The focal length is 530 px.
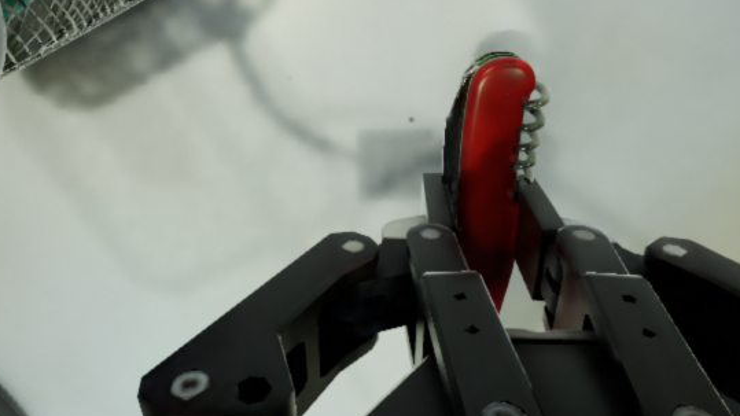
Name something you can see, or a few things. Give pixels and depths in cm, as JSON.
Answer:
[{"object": "red pocket knife", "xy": [472, 181], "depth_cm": 14.9}]

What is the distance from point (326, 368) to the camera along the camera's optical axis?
117 mm

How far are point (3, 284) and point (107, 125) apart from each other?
92mm

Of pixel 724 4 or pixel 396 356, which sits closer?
pixel 724 4

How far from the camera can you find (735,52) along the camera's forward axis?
7.07 inches

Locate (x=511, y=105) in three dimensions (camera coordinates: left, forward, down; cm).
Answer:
(-3.8, 13.8, -2.8)

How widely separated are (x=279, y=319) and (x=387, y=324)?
1.39 inches

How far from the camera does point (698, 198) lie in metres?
0.205

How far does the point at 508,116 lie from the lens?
0.458ft

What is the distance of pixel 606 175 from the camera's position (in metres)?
0.201

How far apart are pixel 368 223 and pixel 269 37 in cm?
8.0

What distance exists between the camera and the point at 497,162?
0.146 meters

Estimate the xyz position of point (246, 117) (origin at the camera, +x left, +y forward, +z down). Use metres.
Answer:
(0.046, 0.194, -0.034)

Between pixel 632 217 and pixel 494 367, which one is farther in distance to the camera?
pixel 632 217

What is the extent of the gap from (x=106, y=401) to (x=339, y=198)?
0.156 metres

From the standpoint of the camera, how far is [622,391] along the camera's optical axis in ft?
0.267

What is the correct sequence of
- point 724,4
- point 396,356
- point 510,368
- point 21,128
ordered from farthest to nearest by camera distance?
1. point 396,356
2. point 21,128
3. point 724,4
4. point 510,368

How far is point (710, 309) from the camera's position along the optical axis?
0.116m
